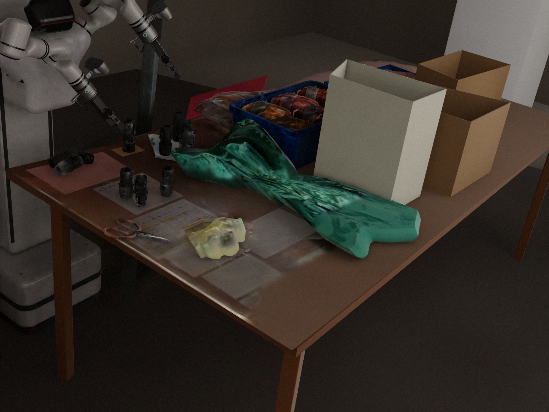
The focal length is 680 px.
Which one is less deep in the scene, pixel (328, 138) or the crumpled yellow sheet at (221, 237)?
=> crumpled yellow sheet at (221, 237)
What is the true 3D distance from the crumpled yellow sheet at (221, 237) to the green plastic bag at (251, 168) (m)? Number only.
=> 0.43
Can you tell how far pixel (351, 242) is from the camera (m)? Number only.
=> 1.99
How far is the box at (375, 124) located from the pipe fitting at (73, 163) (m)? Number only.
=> 1.00
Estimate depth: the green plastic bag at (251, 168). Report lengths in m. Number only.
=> 2.28
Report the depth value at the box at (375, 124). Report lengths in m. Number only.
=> 2.18
